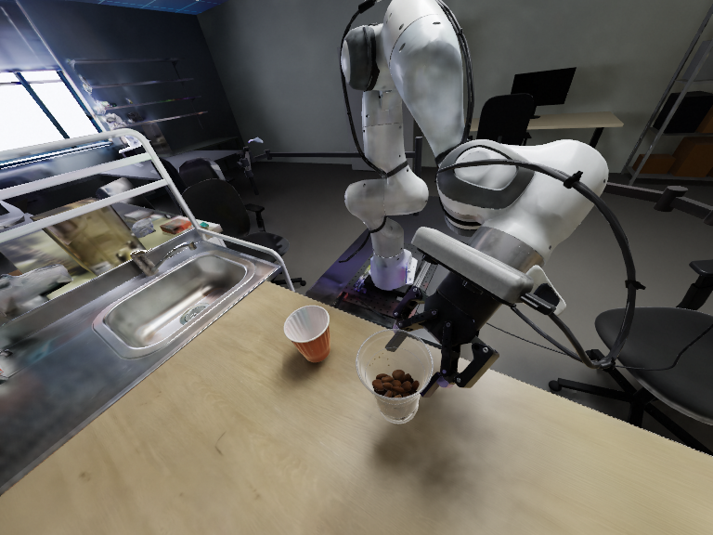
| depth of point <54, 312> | 0.802m. |
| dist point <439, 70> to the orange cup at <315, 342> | 0.518m. |
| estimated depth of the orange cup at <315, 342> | 0.497m. |
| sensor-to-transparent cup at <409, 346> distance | 0.350m. |
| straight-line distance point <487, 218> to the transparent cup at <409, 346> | 0.204m. |
